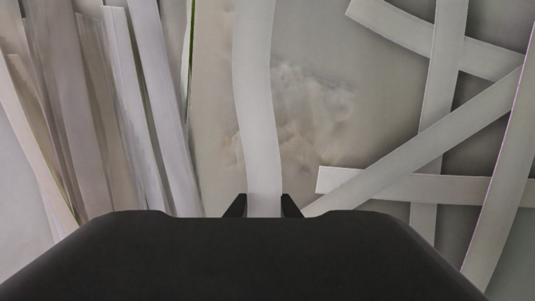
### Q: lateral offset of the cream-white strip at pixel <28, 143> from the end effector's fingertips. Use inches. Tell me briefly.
Looks like 6.3 inches to the left.

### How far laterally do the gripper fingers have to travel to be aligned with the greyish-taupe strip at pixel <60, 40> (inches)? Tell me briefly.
Best guess: 5.4 inches to the left.

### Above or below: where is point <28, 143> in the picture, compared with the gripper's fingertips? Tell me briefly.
Point <28, 143> appears above the gripper's fingertips in the picture.

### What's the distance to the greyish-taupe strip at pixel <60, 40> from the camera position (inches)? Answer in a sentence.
The depth is 7.0 inches.

